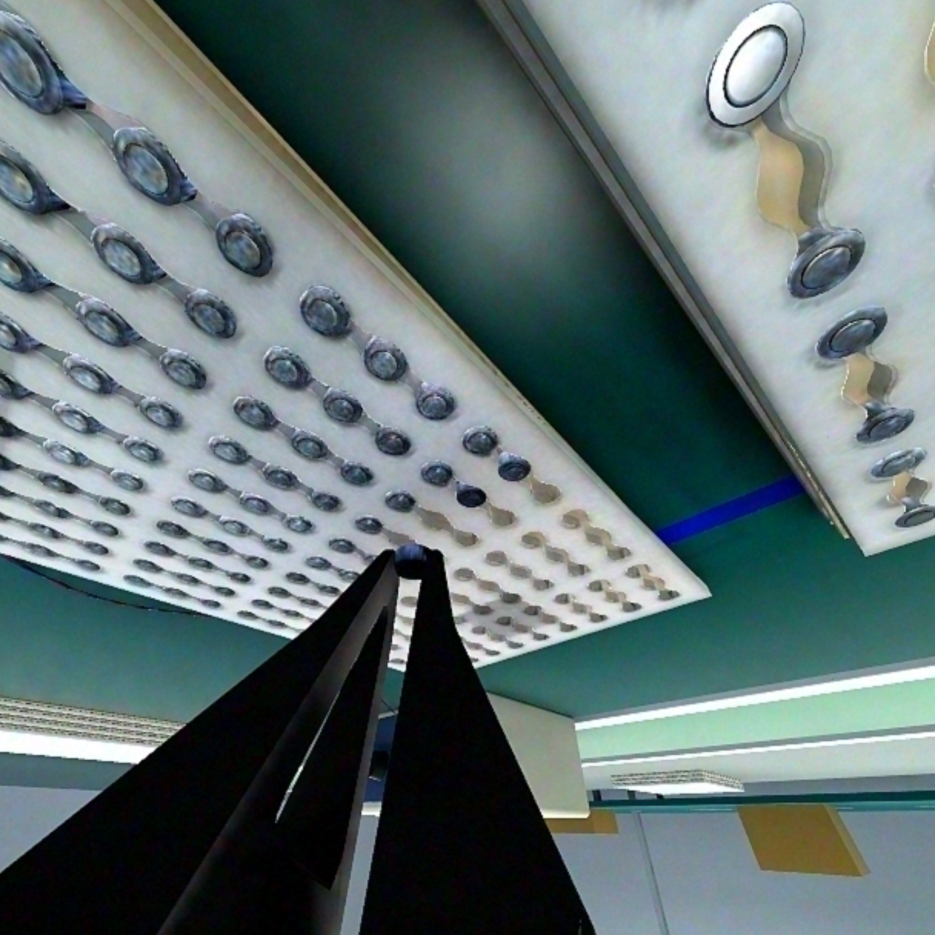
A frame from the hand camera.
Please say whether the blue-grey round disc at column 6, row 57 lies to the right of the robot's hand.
No.

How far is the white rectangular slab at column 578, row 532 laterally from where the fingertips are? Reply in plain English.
It comes to 2.6 inches to the right.

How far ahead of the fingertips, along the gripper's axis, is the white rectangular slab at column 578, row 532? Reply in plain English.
1.6 inches in the pointing direction.

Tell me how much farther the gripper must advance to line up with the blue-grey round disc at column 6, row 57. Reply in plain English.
0.7 inches ahead.

